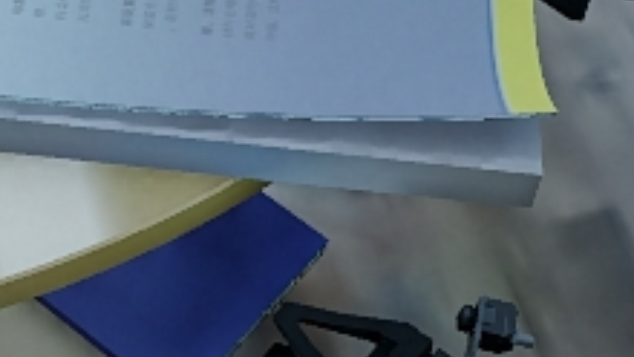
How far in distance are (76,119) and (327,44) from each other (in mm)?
71

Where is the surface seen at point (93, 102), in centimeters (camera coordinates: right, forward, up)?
(-5.6, 33.5, 1.9)

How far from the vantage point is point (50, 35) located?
1.145 ft

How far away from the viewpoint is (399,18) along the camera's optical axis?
36.9 cm

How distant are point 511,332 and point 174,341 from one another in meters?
0.203

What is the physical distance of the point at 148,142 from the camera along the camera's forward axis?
34.0 cm

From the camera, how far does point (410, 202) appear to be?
121.3 cm

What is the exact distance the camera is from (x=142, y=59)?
13.73 inches

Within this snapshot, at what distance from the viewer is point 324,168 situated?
1.133 ft

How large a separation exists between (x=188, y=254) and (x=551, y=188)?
1.694ft

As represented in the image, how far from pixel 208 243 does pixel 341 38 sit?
1.561ft

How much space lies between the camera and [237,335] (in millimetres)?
795

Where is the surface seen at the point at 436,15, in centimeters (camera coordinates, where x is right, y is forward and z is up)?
(3.2, 37.1, 4.4)

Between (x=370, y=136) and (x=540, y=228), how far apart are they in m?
0.893

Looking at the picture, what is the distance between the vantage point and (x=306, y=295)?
1148 millimetres

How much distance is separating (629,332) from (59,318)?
57.1 centimetres

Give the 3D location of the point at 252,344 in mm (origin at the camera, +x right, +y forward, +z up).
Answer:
(-54, 1117, -139)

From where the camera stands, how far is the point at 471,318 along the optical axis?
0.822 m
